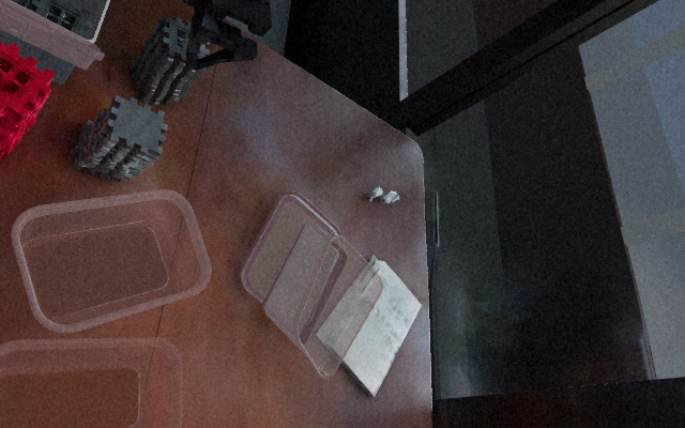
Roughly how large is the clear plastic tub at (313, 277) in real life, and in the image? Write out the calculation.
Physical span ≈ 12.5 cm
Edges: (277, 275), (363, 325)
Apparent span = √((363 − 277)² + (325 − 275)²) = 99 px
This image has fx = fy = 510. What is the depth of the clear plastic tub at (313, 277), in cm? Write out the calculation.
Depth = focal length × physical span ÷ apparent span = 510 × 12.5 ÷ 99 = 64.4 cm
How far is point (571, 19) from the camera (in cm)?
104.2
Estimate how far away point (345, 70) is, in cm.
171.5
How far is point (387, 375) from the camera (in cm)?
72.3
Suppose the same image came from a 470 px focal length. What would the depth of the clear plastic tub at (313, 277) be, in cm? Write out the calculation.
Depth = focal length × physical span ÷ apparent span = 470 × 12.5 ÷ 99 = 59.3 cm
